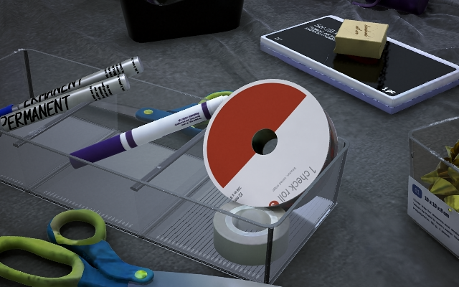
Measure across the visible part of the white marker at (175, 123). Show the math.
Physical size ≈ 1.4 cm
Opposite edges: (172, 114), (178, 130)
Apparent size = √((178 − 172)² + (130 − 114)²) = 17 px
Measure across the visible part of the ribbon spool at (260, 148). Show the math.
Physical size ≈ 9.8 cm
Opposite edges: (221, 192), (311, 93)
Apparent size = √((311 − 221)² + (192 − 93)²) = 134 px
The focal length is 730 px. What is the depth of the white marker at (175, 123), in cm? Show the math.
Depth = focal length × physical size ÷ apparent size = 730 × 1.4 ÷ 17 = 60.1 cm
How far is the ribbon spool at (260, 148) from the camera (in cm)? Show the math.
Depth = focal length × physical size ÷ apparent size = 730 × 9.8 ÷ 134 = 53.4 cm
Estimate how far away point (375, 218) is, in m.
0.553
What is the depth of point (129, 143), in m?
0.584
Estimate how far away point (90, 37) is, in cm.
83.8
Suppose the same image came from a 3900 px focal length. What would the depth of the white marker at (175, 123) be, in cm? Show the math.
Depth = focal length × physical size ÷ apparent size = 3900 × 1.4 ÷ 17 = 321.2 cm
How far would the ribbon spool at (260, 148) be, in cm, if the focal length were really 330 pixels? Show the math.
Depth = focal length × physical size ÷ apparent size = 330 × 9.8 ÷ 134 = 24.1 cm
